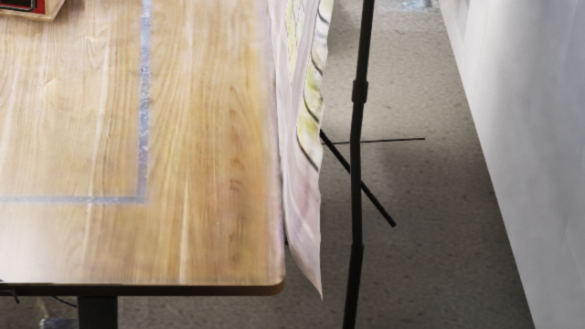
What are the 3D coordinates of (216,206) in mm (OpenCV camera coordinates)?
(-137, 75, 2492)

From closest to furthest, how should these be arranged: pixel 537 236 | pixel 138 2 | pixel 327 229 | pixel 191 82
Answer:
pixel 191 82 → pixel 138 2 → pixel 537 236 → pixel 327 229

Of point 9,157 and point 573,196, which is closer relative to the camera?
point 9,157

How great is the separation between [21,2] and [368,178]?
140.3 cm

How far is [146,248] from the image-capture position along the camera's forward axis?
7.831 ft

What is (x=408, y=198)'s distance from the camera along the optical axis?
3979 mm

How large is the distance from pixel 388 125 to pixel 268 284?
6.551 ft

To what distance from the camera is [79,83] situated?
2784mm

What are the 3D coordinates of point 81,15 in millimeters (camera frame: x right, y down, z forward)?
(-454, -320, 2995)

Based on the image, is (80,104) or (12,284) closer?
(12,284)

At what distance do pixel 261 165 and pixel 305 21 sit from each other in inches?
15.38

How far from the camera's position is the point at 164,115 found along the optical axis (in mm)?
2711

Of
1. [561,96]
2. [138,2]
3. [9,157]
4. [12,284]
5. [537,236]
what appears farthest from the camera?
[537,236]

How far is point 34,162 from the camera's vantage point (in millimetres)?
2565

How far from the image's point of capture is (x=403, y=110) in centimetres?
434.6

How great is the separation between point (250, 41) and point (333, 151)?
2.829 feet

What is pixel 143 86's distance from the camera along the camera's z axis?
2.790 meters

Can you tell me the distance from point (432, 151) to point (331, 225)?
49.1 centimetres

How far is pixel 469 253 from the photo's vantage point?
379.6 centimetres

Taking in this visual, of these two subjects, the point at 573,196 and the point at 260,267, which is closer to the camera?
the point at 260,267

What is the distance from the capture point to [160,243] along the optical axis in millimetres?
2399

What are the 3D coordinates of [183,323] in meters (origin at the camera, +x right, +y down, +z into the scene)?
(-0.276, 0.400, 3.508)

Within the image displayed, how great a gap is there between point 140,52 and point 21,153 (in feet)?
1.374
